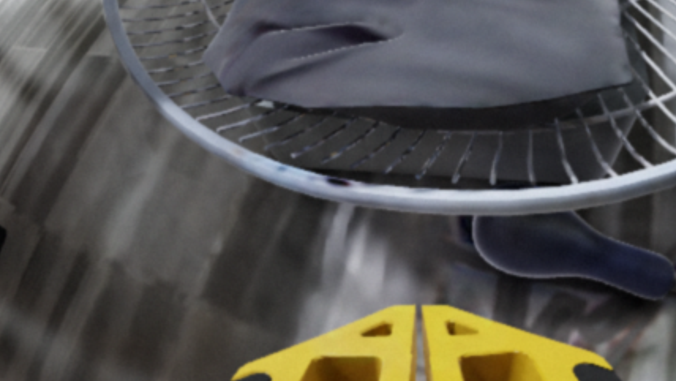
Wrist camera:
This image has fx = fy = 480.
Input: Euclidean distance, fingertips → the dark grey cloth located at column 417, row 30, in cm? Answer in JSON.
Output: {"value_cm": 9}
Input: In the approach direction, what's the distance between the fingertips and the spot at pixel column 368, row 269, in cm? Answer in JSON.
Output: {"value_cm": 10}
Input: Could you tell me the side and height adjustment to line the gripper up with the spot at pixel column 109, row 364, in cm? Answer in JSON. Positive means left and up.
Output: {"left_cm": 15, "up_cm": -11}
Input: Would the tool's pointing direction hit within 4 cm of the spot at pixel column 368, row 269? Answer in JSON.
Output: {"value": false}
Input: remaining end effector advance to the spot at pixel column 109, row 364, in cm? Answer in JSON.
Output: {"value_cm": 6}
